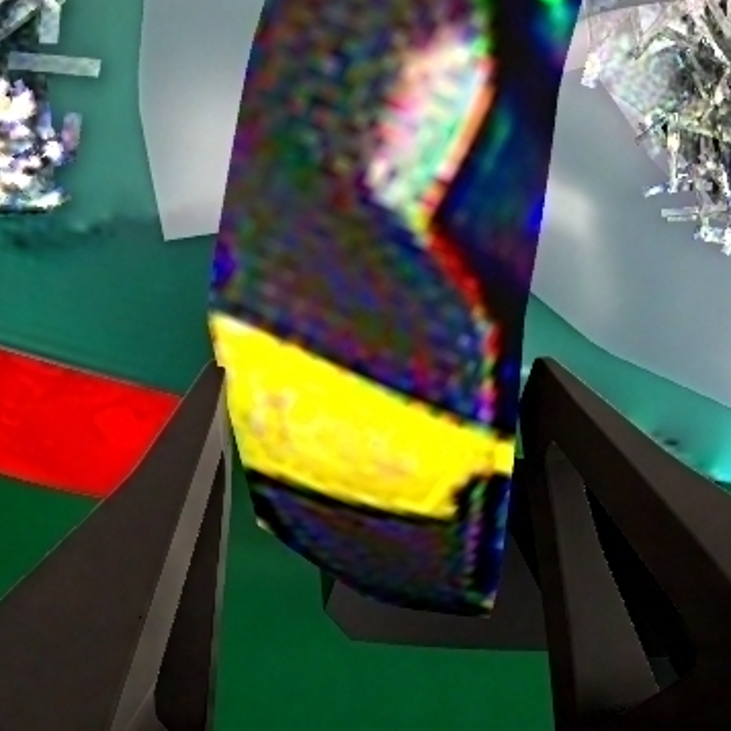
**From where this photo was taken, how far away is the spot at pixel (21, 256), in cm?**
16.7

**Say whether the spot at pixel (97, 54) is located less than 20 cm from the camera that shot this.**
yes

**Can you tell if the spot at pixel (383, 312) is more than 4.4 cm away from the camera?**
yes

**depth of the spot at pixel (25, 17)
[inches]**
5.4

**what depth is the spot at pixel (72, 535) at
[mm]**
59

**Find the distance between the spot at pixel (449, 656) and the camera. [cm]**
135.7

